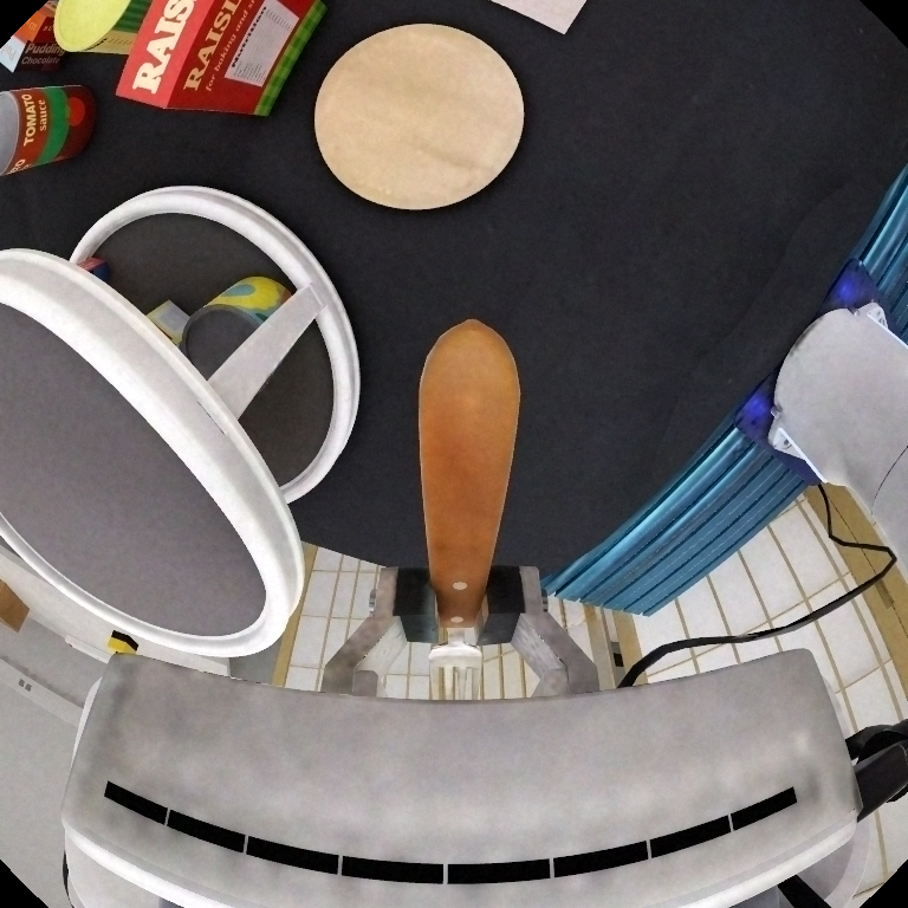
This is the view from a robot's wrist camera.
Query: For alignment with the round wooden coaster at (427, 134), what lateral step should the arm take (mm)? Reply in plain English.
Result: For the fingers to line up with the round wooden coaster at (427, 134), the hand should shift 17 mm left.
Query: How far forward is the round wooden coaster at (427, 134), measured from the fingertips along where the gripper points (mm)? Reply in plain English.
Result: For the fingertips to be even with the round wooden coaster at (427, 134), the arm must advance 202 mm.
